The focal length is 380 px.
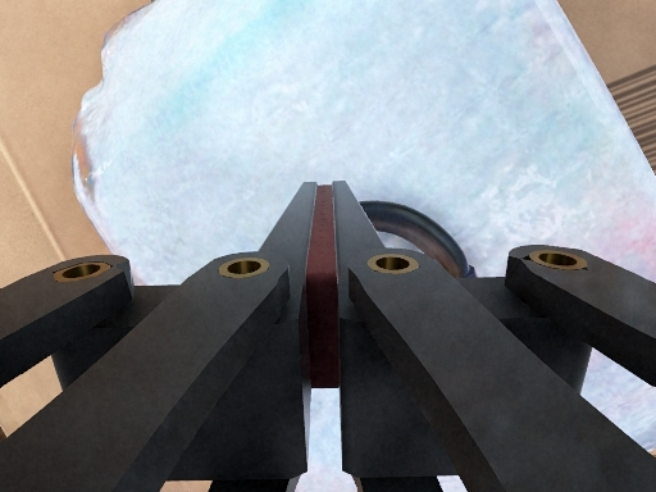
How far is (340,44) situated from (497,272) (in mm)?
115

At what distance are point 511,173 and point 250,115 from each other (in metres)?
0.11

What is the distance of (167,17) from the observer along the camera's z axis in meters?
0.19

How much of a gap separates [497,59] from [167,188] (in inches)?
5.95

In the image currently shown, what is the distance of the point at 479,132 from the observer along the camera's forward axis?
6.01 inches

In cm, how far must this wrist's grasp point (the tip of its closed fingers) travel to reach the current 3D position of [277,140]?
5.9

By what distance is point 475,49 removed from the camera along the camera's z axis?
14.7 cm

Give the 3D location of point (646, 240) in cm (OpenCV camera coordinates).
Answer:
(12.8, -0.2, 15.4)

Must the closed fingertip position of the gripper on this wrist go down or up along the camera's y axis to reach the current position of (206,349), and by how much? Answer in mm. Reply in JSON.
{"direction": "down", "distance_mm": 17}

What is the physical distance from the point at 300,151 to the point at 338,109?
0.02m

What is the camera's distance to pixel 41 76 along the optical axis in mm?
261

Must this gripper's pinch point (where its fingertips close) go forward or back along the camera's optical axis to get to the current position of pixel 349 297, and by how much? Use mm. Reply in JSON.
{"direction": "back", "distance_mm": 78}

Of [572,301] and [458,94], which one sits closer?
[572,301]

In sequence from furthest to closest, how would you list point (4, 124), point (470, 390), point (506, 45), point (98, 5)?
point (4, 124) > point (98, 5) > point (506, 45) > point (470, 390)

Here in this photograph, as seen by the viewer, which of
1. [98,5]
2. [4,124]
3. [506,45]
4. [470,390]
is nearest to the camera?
[470,390]

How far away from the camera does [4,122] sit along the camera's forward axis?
0.27 m

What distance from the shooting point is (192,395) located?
0.088 feet

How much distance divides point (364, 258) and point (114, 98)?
198 mm

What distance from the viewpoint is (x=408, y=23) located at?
0.15 m

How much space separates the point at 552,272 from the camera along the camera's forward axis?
0.138ft

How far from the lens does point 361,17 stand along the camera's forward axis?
0.495 feet

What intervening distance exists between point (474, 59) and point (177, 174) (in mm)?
135

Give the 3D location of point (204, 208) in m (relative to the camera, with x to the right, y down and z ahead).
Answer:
(-0.057, -0.018, 0.177)

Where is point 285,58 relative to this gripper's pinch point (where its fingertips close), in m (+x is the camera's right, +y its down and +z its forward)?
(-0.017, -0.069, 0.034)

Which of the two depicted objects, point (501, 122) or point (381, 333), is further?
point (501, 122)

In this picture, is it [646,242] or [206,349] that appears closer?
[206,349]

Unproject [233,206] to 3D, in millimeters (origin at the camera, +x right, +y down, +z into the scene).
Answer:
(-43, -18, 174)
